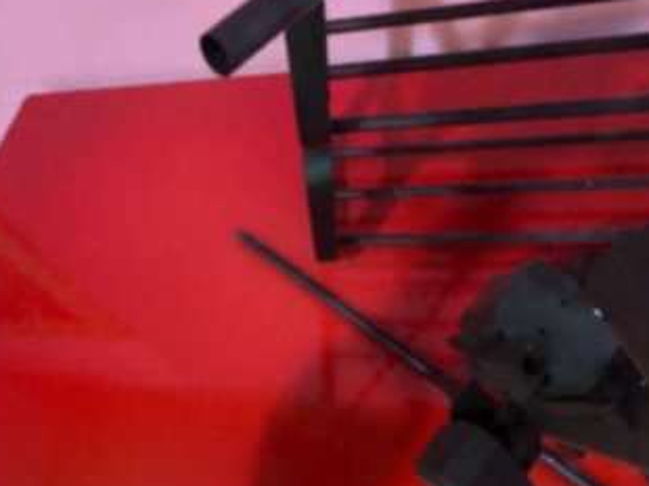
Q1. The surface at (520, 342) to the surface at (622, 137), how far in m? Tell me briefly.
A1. approx 0.362 m

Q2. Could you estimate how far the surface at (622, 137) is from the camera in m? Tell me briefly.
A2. About 0.489 m.

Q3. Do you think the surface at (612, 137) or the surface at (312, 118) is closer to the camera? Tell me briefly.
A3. Looks like the surface at (312, 118).

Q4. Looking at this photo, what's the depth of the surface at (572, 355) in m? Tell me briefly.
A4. Estimated at 0.230 m.

